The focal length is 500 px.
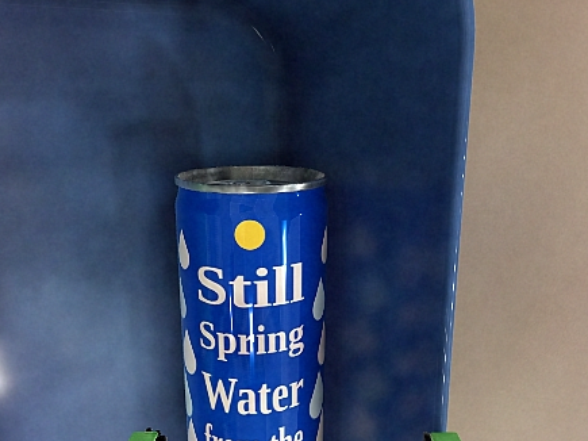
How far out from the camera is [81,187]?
17.8cm

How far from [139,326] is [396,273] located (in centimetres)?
10.4

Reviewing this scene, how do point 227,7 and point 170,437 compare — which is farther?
point 170,437

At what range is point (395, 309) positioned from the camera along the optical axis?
6.02 inches

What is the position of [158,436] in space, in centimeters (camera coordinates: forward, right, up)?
(12.2, -3.3, -5.3)

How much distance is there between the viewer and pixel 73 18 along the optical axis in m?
0.171

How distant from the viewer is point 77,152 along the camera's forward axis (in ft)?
0.579

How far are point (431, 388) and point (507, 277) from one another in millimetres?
162

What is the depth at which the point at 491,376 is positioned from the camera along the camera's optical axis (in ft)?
0.955

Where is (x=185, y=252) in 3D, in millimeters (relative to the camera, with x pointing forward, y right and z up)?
(163, -35, -10)

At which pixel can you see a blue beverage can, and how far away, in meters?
(242,295), 0.156 meters

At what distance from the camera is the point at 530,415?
1.023 feet

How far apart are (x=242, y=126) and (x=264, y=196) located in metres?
0.059

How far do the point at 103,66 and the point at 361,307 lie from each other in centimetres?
12.2

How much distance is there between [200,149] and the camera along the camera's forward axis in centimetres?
19.5

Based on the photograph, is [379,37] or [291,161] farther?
[291,161]

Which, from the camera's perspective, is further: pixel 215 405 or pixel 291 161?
pixel 291 161

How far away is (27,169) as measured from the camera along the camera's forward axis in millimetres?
171
